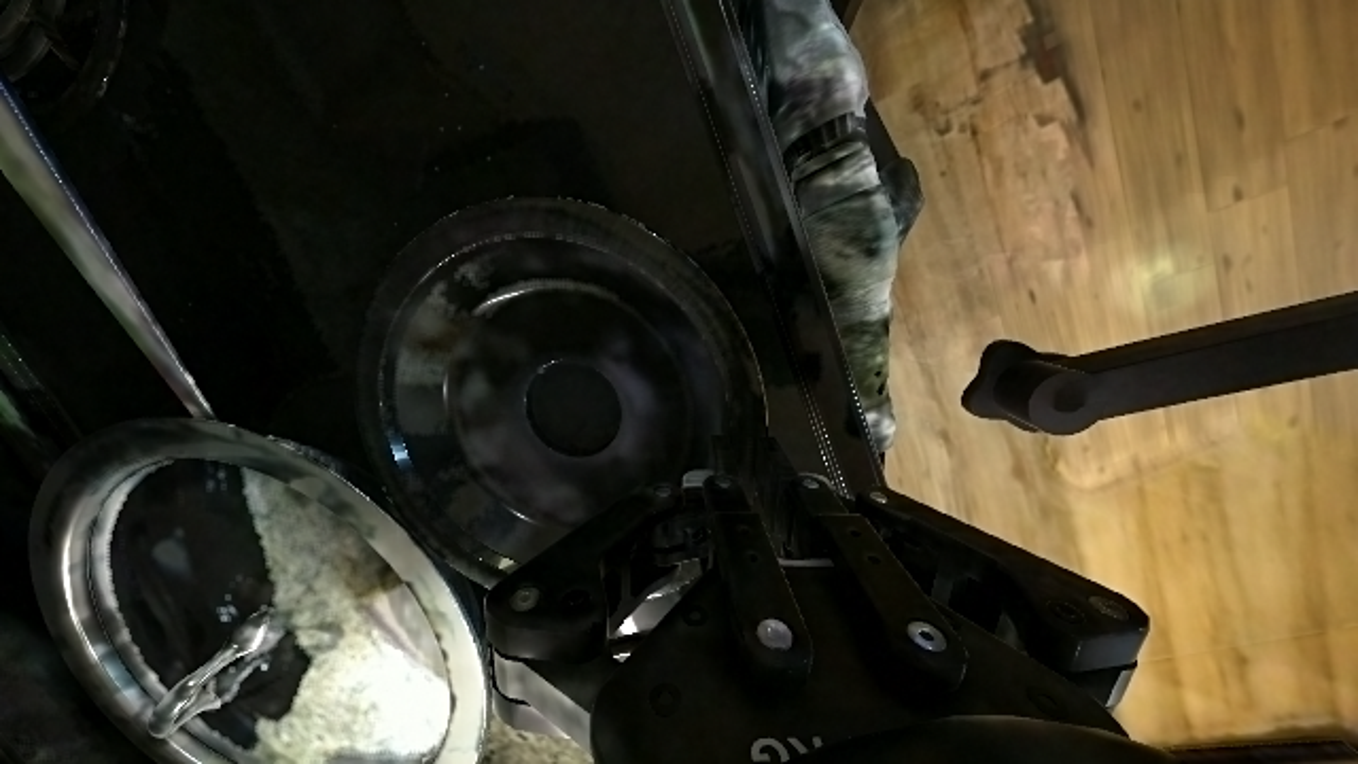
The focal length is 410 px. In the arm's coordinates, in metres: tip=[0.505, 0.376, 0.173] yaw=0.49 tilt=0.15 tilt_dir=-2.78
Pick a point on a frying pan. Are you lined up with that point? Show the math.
Frying pan: pixel (102, 274)
Going straight down, the gripper lands at: (737, 405)
Gap right in the image ≈ -0.287 m
Gap up in the image ≈ 0.060 m
Image right, in the arm's axes = (cos(yaw), sin(yaw)) = (cos(0.49), sin(0.49)) = (0.882, 0.471)
Image up, in the arm's axes = (-sin(yaw), cos(yaw)) = (-0.471, 0.882)
Move = gap right × image right + gap up × image up = -0.287 × (0.882, 0.471) + 0.060 × (-0.471, 0.882) = (-0.281, -0.082) m
New position = tip + move = (0.505, 0.376) + (-0.281, -0.082) = (0.224, 0.294) m
Length of the move = √((-0.281)² + (-0.082)²) = 0.293 m
Lined up (within 0.02 m)? 0.293 ≥ 0.02, so no
